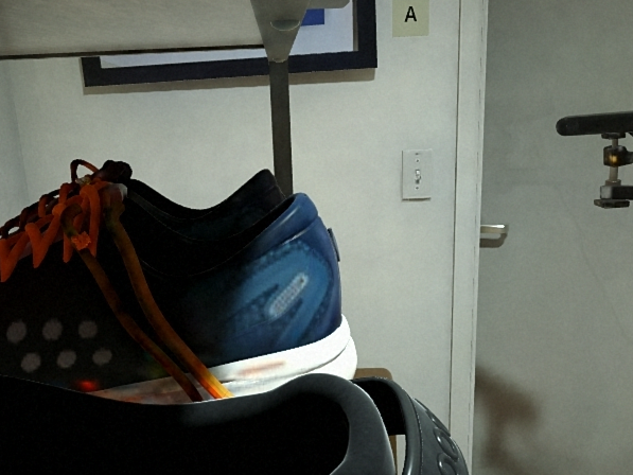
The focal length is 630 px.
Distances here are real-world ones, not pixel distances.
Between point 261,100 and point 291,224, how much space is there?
1.121m

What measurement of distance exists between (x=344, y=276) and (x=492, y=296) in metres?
0.584

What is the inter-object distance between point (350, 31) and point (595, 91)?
2.337 feet

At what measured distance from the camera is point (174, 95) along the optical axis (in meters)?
1.380

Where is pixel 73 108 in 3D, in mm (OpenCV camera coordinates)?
(-536, -284, 1385)

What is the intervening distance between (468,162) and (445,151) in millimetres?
54

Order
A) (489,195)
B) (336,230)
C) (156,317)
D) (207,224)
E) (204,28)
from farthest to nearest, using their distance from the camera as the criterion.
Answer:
(489,195) > (336,230) > (207,224) > (204,28) > (156,317)

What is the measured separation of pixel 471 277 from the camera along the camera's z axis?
146.7cm

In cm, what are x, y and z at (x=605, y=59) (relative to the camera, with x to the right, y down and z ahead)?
(72.3, -44.4, 163.3)

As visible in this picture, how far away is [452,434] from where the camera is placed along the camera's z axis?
61.51 inches

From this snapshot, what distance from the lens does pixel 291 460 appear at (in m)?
0.164

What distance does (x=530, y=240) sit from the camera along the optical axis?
178.5 cm

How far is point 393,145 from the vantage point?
1408mm

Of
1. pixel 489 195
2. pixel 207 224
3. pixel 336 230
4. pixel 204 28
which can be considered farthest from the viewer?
pixel 489 195

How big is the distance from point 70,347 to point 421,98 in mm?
1199

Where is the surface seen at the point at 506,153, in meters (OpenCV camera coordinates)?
(0.513, -0.228, 1.749)

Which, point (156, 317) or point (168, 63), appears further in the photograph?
point (168, 63)

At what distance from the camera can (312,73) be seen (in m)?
1.371

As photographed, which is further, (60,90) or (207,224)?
(60,90)

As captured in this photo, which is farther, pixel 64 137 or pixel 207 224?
pixel 64 137

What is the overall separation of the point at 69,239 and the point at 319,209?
115.7 cm

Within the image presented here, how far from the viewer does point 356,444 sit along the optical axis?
12.1 cm

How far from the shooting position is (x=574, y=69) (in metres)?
1.658
